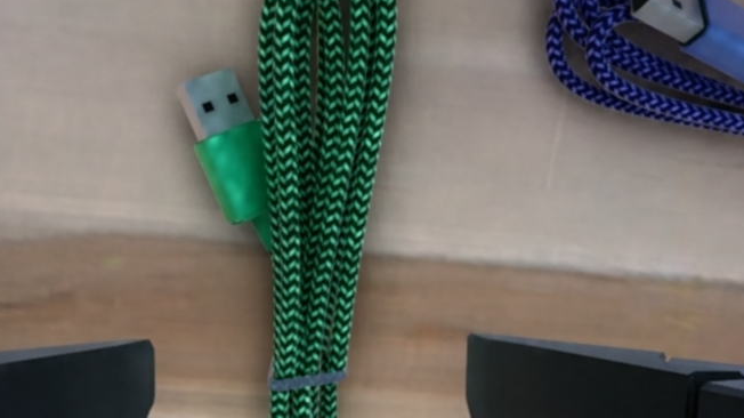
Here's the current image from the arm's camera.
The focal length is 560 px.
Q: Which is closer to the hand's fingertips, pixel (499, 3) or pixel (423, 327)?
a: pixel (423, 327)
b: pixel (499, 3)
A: a: pixel (423, 327)
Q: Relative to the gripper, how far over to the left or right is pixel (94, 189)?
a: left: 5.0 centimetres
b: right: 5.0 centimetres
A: a: left: 5.0 centimetres
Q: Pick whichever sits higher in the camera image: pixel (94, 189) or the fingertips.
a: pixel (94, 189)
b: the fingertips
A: a: pixel (94, 189)
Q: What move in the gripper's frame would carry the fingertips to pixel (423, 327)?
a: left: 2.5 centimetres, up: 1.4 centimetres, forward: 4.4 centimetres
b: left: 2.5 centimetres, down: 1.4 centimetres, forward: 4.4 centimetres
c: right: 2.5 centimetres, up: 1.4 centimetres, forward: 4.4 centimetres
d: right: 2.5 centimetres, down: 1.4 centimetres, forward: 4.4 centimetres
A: d: right: 2.5 centimetres, down: 1.4 centimetres, forward: 4.4 centimetres
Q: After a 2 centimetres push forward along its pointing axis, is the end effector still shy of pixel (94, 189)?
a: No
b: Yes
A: b: Yes
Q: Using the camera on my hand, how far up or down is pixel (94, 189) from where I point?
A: Up: 2.0 centimetres.
